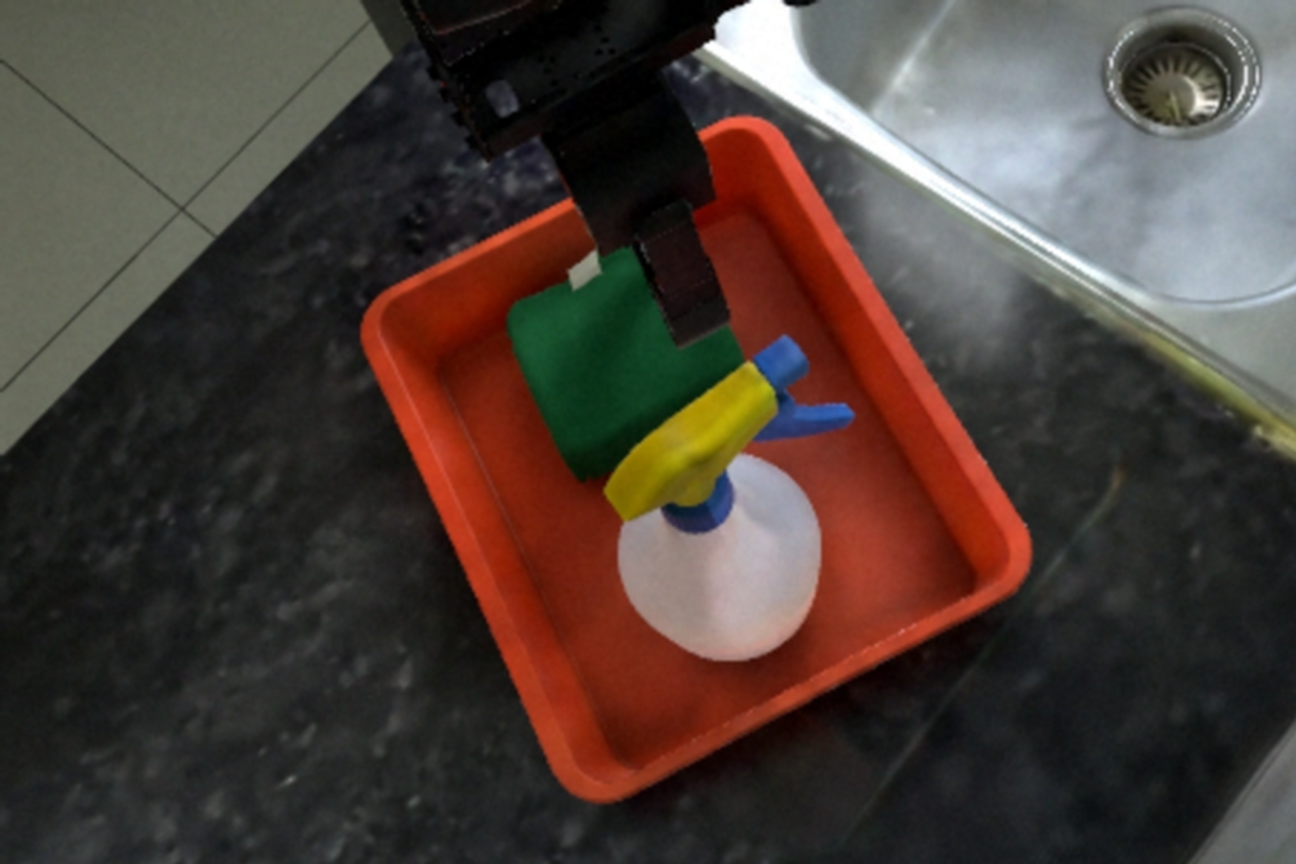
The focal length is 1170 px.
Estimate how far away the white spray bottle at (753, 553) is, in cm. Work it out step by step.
Real size ≈ 9.3 cm
Endpoints: (643, 618), (815, 517)
Size in the image = √((815 - 643)² + (618 - 517)²) = 199 px
Distance = focal length · real size / size in the image = 1170 · 9.3 / 199 = 54.7 cm
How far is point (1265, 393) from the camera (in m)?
0.608
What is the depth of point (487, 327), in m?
0.659
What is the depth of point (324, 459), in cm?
65.9
